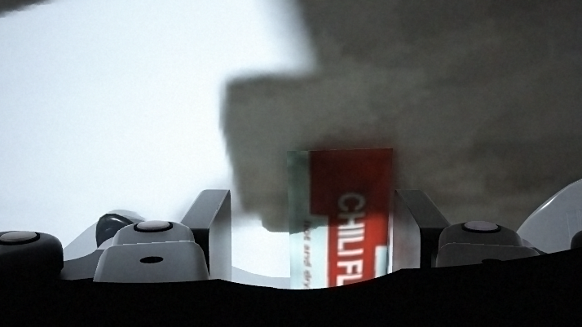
the spot at pixel column 25, row 161 from fingertips, gripper axes:
0.070 meters left, 0.014 meters up, 0.019 meters forward.
gripper-frame offset to the spot at pixel column 234, row 183:
0.019 meters left, 0.008 meters up, 0.020 meters forward.
tip-to-spot at pixel column 395, row 103 offset:
0.020 meters right, 0.029 meters up, 0.011 meters forward.
